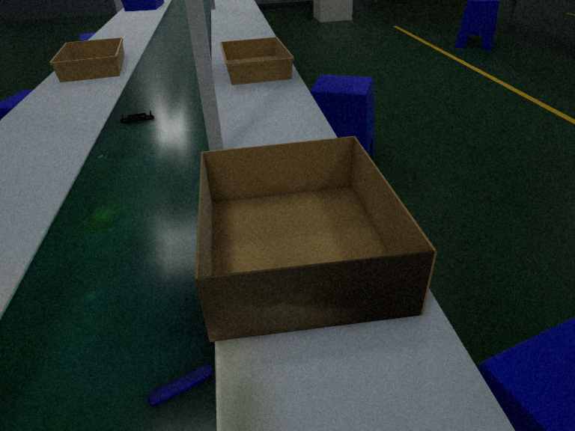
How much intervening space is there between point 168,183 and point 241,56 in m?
0.92

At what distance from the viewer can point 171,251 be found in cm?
66.4

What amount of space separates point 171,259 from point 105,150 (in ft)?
1.55

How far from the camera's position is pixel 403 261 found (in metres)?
0.47

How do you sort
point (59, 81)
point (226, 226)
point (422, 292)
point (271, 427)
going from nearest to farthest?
1. point (271, 427)
2. point (422, 292)
3. point (226, 226)
4. point (59, 81)

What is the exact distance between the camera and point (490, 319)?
135.8cm

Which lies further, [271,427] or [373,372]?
[373,372]

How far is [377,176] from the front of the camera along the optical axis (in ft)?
2.06

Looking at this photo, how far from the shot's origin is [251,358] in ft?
1.60

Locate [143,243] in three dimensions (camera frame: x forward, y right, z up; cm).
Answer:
(68.3, -24.0, -4.7)

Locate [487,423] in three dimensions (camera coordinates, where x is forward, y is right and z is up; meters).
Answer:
(0.415, 0.203, -0.211)

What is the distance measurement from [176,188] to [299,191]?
25.1 cm

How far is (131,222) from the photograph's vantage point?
73.3 centimetres

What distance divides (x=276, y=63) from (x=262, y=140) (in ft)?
1.50

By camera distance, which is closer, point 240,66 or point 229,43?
point 240,66

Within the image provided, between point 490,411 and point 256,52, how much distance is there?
1461mm

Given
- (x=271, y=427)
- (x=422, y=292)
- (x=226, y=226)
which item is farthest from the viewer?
(x=226, y=226)

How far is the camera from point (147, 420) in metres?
0.43

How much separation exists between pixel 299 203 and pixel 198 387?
0.38m

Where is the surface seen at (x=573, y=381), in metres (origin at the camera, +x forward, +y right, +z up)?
(0.707, 0.493, -0.286)

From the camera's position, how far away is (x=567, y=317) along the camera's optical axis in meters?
1.35

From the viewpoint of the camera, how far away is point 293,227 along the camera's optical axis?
2.261 feet

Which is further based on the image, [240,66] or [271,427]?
[240,66]
